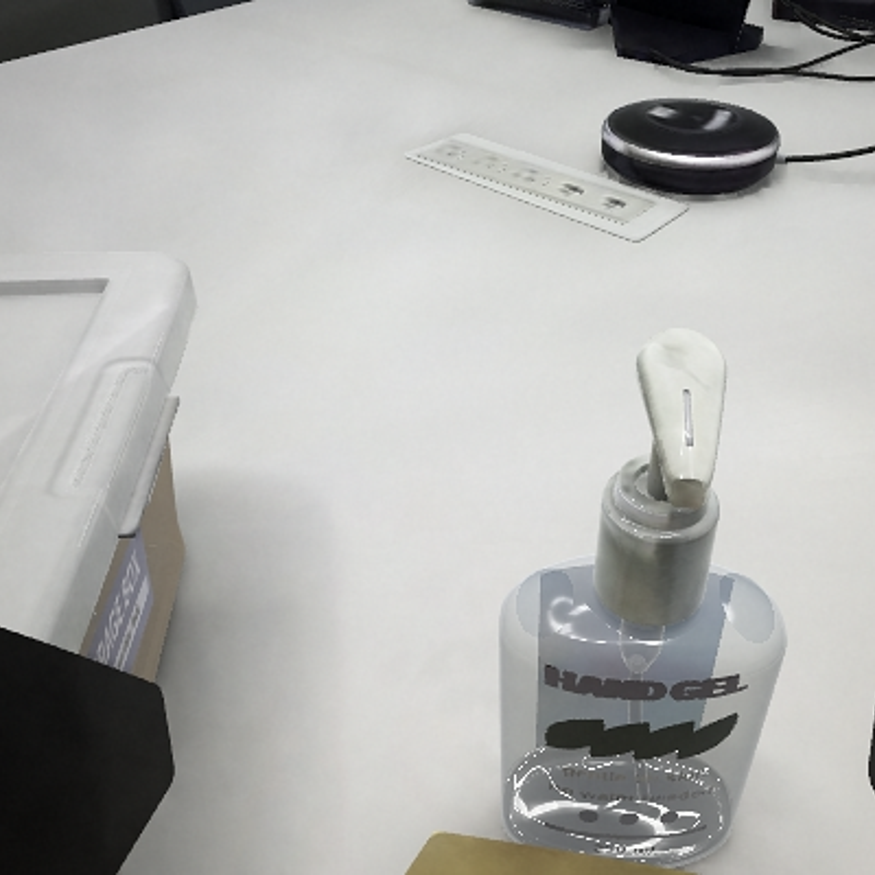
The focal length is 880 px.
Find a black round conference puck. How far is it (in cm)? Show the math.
Position in the image: (648, 158)
Endpoints: (602, 146), (780, 146)
Size in pixels = 780 − 602 = 178 px
True size ≈ 13.3 cm
Depth = focal length × true size / size in pixels = 880 × 13.3 / 178 = 65.8 cm
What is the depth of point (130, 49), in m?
0.89
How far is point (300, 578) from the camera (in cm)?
35.5
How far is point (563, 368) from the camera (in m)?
0.47
